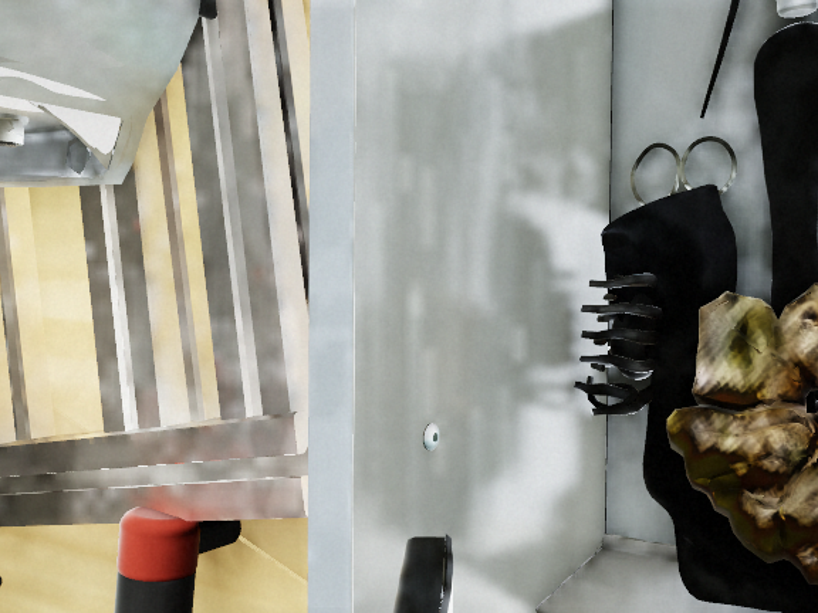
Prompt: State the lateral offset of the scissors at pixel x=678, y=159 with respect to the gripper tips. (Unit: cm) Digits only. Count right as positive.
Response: +6.4

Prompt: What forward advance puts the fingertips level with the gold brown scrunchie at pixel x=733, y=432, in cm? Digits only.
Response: 18.6

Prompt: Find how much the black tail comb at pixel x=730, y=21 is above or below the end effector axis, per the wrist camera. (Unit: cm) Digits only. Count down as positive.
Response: -11.7

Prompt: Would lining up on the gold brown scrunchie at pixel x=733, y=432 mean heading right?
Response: Yep

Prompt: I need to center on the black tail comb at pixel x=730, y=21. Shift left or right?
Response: right

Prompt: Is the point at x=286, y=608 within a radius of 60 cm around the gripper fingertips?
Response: Yep

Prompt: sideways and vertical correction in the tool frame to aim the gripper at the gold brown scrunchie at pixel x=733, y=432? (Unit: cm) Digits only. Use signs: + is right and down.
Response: [+6.9, +3.5]

